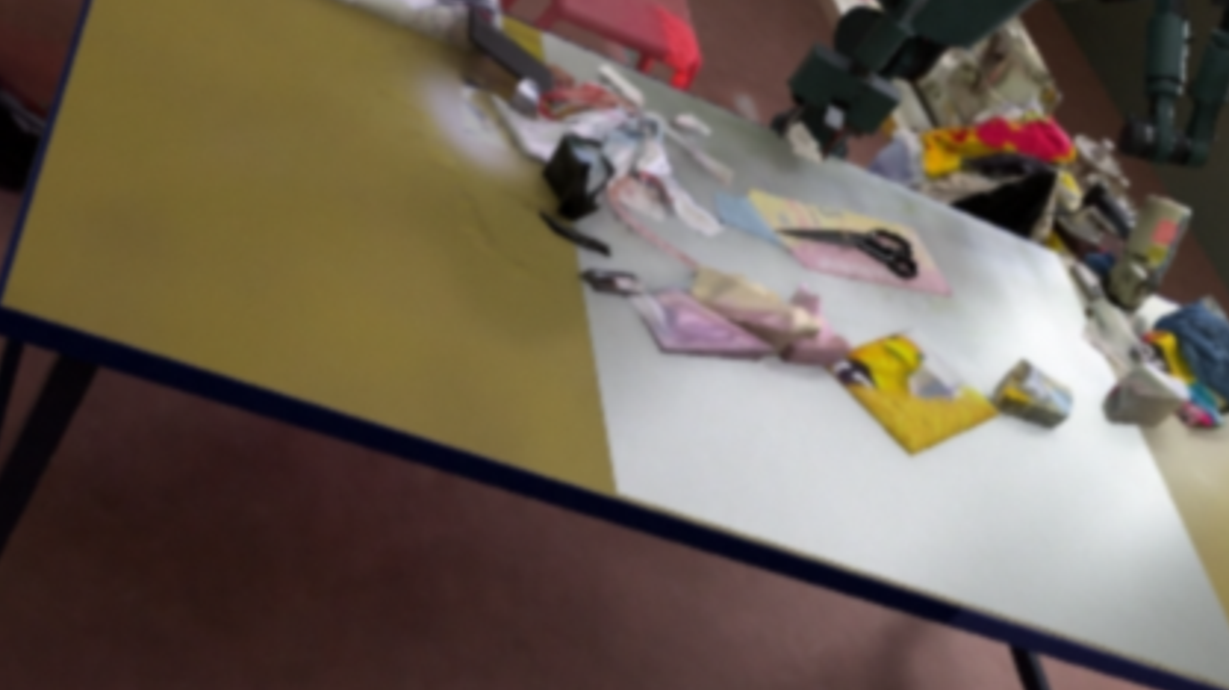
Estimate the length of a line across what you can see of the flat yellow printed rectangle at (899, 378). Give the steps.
Actual size ≈ 16.9 cm
Edges: (866, 345), (957, 436)
Size in pixels = √((957 - 866)² + (436 - 345)²) = 129 px
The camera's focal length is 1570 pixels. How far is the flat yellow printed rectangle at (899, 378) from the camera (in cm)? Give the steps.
Distance = focal length · actual size / size in pixels = 1570 · 16.9 / 129 = 205.7 cm
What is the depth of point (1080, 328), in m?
2.554
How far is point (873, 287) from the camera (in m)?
2.299
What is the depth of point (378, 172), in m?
1.880
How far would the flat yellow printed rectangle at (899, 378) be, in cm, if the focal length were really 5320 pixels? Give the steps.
Distance = focal length · actual size / size in pixels = 5320 · 16.9 / 129 = 697.0 cm
